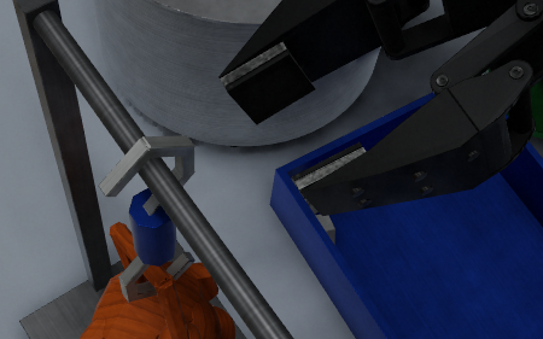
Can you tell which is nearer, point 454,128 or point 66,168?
point 454,128

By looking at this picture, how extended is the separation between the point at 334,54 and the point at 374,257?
7.71 inches

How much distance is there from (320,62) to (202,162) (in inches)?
8.25

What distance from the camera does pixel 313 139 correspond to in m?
0.47

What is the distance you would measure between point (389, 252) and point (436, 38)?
19.6 cm

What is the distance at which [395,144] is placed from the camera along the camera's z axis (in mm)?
214

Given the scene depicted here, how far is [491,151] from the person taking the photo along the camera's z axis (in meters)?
0.23

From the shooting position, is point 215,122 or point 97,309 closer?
point 97,309

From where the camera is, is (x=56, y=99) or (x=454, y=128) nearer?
(x=454, y=128)

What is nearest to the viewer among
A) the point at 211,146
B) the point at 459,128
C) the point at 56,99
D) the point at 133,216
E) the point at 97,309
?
the point at 459,128

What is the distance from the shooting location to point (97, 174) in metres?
0.45

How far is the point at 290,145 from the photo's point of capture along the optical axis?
1.530 ft

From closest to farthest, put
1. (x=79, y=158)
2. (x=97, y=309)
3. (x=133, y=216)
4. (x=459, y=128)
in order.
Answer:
1. (x=459, y=128)
2. (x=133, y=216)
3. (x=79, y=158)
4. (x=97, y=309)

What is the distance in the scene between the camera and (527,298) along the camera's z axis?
1.404 ft

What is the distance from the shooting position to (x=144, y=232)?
23.7 centimetres

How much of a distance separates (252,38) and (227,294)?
0.08 m

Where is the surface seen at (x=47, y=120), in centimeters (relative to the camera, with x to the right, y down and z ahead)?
(-7.4, -1.6, 27.9)

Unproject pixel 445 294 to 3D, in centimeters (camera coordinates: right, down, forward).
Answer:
(8.6, 6.2, 42.6)

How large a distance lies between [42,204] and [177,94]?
9.2 cm

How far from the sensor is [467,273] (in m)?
0.43

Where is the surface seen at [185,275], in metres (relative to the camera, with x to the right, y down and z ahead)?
(-0.034, 0.042, 0.335)

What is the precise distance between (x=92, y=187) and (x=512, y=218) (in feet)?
0.76

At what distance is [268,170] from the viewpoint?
458mm
